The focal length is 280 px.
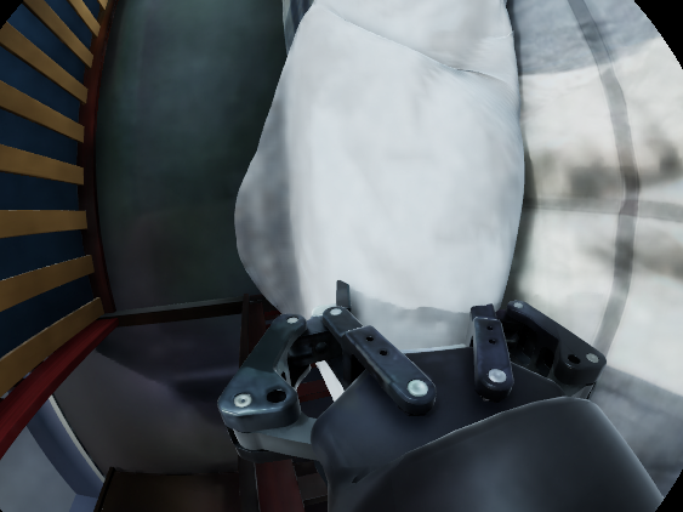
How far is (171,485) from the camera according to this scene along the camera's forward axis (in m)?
0.848

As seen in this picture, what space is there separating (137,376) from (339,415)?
1269mm

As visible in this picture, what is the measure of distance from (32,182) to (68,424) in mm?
1275

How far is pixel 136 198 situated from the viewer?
31.67 inches

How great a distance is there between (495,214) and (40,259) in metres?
0.913

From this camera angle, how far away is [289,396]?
71mm

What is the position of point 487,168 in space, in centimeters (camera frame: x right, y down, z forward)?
(6.4, -3.9, 10.8)

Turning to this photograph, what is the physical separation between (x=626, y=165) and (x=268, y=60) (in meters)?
1.132

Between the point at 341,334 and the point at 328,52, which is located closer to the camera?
the point at 341,334

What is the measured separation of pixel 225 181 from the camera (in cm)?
90.0

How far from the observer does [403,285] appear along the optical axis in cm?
12.7

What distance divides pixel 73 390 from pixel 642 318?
1.676 meters

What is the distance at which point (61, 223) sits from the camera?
0.523m

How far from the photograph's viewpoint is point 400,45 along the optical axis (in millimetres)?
115

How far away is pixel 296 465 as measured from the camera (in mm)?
1096

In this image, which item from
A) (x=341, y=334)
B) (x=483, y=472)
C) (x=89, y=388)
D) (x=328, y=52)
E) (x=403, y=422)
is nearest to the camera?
(x=483, y=472)

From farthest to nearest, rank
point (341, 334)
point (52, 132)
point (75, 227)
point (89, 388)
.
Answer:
point (89, 388)
point (75, 227)
point (52, 132)
point (341, 334)

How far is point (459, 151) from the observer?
0.361 feet

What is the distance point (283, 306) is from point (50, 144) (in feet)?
2.856

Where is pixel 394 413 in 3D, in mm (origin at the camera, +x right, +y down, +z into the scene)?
(15, 43, 67)

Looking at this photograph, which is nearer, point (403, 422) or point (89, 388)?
point (403, 422)

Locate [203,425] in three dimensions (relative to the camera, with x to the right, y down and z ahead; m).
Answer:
(-0.624, 0.765, 0.999)

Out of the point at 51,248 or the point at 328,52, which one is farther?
the point at 51,248
